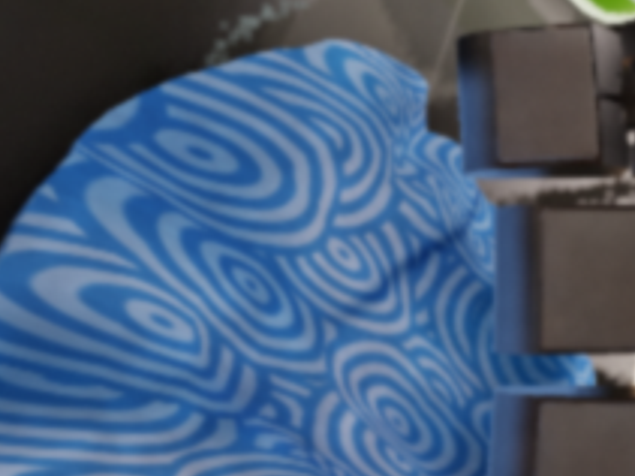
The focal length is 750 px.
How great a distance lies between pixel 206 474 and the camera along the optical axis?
11.0 centimetres

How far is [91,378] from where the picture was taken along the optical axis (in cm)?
9.8

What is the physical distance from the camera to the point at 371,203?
0.143m

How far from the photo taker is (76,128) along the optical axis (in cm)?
13.1

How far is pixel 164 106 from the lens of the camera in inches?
5.21

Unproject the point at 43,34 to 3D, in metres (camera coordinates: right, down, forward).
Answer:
(-0.051, -0.038, 0.130)

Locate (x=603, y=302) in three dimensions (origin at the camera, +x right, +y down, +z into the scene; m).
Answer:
(0.053, 0.012, 0.133)

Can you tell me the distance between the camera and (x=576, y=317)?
13.4cm

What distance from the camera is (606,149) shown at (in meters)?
0.138

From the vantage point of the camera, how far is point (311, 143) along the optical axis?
5.29 inches

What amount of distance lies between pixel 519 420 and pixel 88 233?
3.33 inches

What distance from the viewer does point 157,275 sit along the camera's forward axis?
0.363ft

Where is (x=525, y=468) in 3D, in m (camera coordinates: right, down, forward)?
(0.039, 0.044, 0.134)
